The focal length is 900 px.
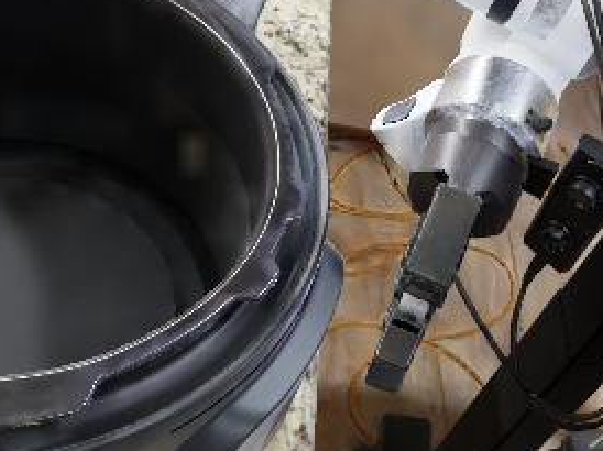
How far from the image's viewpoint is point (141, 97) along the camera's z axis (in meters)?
0.43

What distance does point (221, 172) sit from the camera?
16.57 inches

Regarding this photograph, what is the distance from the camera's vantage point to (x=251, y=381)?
0.33 meters

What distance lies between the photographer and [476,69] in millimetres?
601

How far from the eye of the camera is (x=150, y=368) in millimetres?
300

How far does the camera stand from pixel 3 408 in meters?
0.27

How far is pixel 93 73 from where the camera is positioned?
0.43m

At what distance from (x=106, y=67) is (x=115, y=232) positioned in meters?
0.08

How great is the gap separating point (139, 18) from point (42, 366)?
0.15 m

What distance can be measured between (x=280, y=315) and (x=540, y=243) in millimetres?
377

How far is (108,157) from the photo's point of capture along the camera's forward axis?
0.48 metres

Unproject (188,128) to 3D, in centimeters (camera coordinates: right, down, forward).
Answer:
(-5.2, -4.6, 42.9)

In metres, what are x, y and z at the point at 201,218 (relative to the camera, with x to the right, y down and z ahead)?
(-0.048, -0.004, 0.458)

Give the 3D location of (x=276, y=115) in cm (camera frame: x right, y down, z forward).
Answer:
(-1.0, -4.4, 35.9)

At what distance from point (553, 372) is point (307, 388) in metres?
0.39

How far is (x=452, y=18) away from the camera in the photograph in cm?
144.5

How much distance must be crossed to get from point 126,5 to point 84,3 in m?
0.02

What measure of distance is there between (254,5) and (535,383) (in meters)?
0.57
